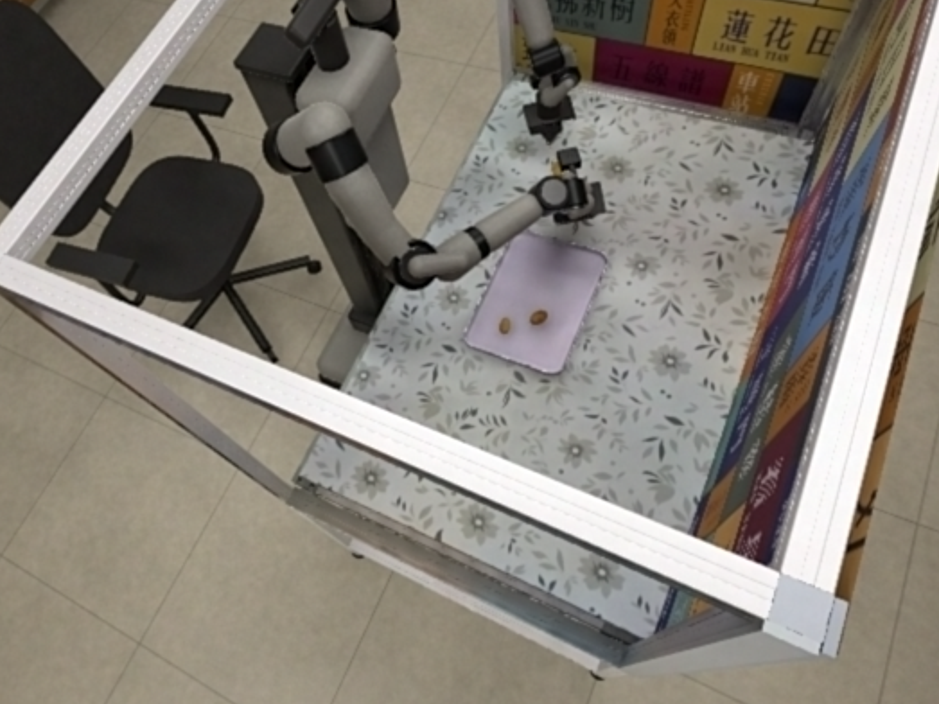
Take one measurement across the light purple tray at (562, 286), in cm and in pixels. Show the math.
True size ≈ 21.9 cm
Edges: (488, 280), (585, 320)
Apparent size = √((585 − 488)² + (320 − 280)²) = 105 px
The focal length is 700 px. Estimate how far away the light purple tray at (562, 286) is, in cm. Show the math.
Depth = focal length × true size ÷ apparent size = 700 × 21.9 ÷ 105 = 146.0 cm
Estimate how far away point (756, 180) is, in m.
1.497
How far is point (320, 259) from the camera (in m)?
2.556
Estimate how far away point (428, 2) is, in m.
3.044
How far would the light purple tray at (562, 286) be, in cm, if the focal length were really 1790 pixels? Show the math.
Depth = focal length × true size ÷ apparent size = 1790 × 21.9 ÷ 105 = 373.3 cm
